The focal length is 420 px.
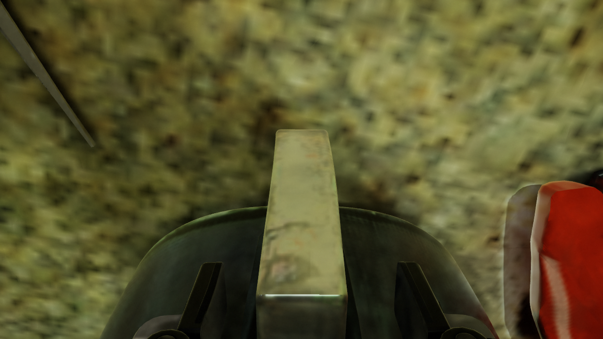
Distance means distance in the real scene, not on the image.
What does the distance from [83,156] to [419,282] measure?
25.0 cm

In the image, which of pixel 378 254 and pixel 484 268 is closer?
pixel 378 254

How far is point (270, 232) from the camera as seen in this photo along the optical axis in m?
0.16

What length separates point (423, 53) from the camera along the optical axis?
0.26 metres

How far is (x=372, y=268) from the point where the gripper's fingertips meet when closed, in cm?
8.6

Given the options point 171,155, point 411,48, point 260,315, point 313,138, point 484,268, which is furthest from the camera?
point 484,268

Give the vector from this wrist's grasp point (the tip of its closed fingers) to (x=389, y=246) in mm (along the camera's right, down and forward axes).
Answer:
(51, 7, 100)

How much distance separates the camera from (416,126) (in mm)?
281

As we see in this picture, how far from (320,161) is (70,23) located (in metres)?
0.17

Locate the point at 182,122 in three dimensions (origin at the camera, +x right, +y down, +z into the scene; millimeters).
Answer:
(-79, -32, 277)

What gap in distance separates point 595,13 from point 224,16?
0.721ft

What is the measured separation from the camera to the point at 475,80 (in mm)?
266

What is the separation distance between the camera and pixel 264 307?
0.14 m

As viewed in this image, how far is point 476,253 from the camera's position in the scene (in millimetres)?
335

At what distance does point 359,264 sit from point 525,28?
17.3 centimetres

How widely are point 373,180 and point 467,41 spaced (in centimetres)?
10.9

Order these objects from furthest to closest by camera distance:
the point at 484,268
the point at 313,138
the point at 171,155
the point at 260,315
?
the point at 484,268 > the point at 171,155 > the point at 313,138 > the point at 260,315

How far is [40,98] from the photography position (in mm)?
268

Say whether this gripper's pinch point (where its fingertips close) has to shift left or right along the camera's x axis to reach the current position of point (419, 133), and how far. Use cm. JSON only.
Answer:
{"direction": "right", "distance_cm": 7.7}

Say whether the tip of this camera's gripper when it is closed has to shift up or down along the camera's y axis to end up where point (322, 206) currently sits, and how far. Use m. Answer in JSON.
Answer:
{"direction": "up", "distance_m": 0.024}

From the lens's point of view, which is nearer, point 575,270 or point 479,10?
point 479,10

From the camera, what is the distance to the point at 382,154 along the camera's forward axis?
29.1 cm

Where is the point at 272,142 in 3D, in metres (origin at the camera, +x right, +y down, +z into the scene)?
(-0.020, -0.018, 0.286)

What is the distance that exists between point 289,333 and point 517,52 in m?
0.22

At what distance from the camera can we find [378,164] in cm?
29.5

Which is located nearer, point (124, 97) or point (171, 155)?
point (124, 97)

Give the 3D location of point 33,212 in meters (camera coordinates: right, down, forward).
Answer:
(-0.200, 0.032, 0.311)
